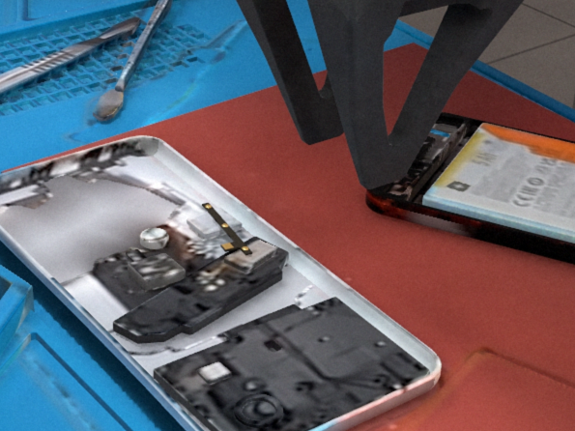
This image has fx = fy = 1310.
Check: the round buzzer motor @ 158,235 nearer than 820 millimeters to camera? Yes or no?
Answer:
yes
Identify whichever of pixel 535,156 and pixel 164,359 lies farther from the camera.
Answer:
pixel 535,156
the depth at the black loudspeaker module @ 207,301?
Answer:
390 millimeters
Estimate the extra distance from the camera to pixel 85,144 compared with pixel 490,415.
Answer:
141 millimeters
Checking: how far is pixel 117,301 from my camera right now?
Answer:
395 millimeters
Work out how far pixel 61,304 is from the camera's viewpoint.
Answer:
410 millimeters
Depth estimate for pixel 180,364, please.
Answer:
365 millimeters
